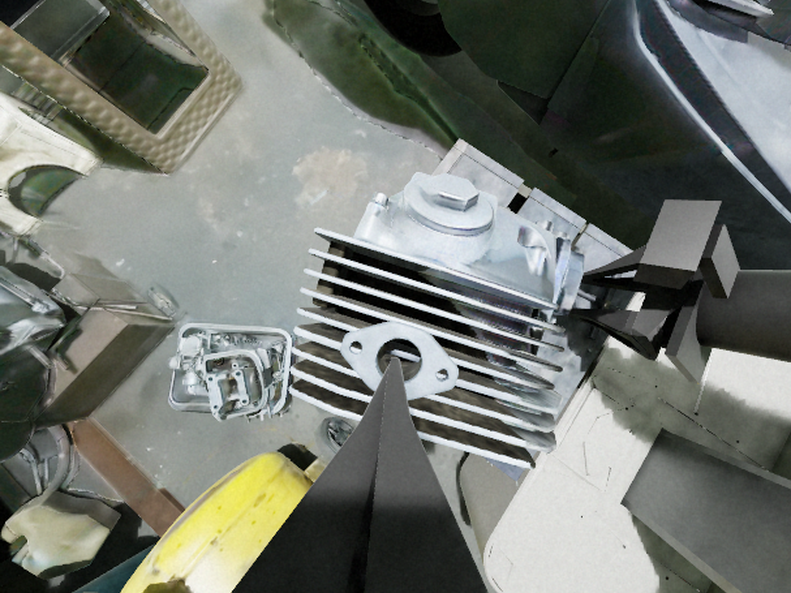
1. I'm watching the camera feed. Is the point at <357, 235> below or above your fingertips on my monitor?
above
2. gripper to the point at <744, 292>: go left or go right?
right
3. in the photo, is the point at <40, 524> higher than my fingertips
no
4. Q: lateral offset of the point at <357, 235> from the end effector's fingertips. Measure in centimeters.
left: 2.2 centimeters
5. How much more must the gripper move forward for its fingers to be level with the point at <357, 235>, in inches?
2.3 inches
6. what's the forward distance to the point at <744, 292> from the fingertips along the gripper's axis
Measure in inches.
2.3 inches
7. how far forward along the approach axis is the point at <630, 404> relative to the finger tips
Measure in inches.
4.6 inches
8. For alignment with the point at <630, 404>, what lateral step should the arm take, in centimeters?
right: 31.9 centimeters
